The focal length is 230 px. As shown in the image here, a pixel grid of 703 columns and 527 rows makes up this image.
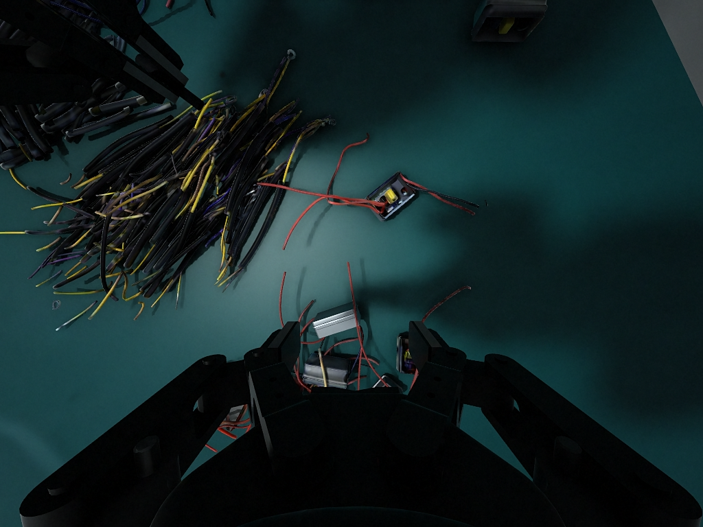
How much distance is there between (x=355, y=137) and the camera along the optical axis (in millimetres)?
223

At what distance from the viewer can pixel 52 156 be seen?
23.2 centimetres

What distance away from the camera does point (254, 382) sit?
0.247ft

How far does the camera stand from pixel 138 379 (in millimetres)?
267

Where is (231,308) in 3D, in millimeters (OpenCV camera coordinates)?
(-132, 49, 252)

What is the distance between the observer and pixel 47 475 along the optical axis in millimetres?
291

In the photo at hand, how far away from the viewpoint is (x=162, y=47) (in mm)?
132

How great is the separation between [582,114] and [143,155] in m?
0.41

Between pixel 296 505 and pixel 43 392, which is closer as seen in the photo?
pixel 296 505

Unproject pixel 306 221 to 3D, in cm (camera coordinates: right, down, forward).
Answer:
(-4.6, -4.3, 23.6)

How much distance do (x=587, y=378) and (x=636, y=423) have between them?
0.270 feet

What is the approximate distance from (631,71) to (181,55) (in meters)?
0.41

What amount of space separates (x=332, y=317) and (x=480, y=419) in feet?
0.70

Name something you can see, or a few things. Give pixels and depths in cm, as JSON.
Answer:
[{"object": "grey module", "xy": [325, 324], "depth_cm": 22.3}]

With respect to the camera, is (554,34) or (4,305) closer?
(554,34)

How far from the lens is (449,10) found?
0.673 feet

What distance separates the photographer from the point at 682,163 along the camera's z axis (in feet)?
0.72

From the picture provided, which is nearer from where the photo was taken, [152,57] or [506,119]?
[152,57]
